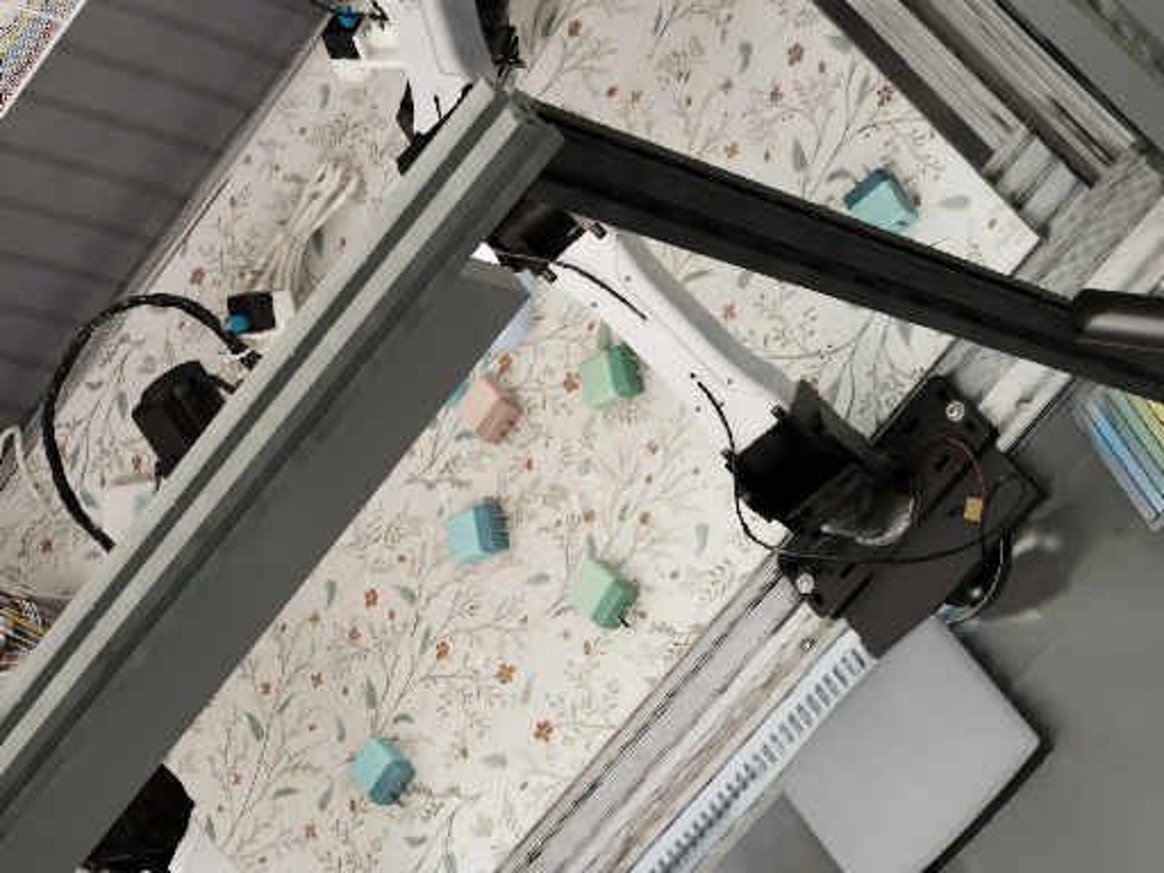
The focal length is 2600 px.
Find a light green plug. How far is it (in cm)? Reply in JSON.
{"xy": [589, 594], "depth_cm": 210.8}
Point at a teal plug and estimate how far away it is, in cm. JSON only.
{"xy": [874, 201], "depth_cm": 199.1}
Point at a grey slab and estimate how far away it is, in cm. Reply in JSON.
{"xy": [887, 810], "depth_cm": 191.9}
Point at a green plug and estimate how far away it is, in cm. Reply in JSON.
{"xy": [626, 383], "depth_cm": 211.5}
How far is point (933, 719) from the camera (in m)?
1.91
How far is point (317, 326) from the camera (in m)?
1.05
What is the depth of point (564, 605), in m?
2.16
